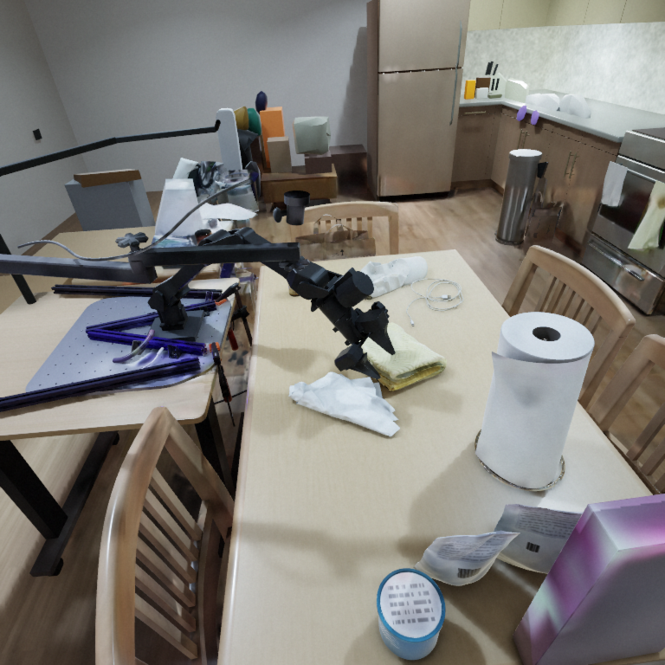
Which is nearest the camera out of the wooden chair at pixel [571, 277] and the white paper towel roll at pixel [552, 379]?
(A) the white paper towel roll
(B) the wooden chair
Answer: A
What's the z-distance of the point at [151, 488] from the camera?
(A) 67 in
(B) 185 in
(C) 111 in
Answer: A
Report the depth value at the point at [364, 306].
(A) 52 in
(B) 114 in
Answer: A
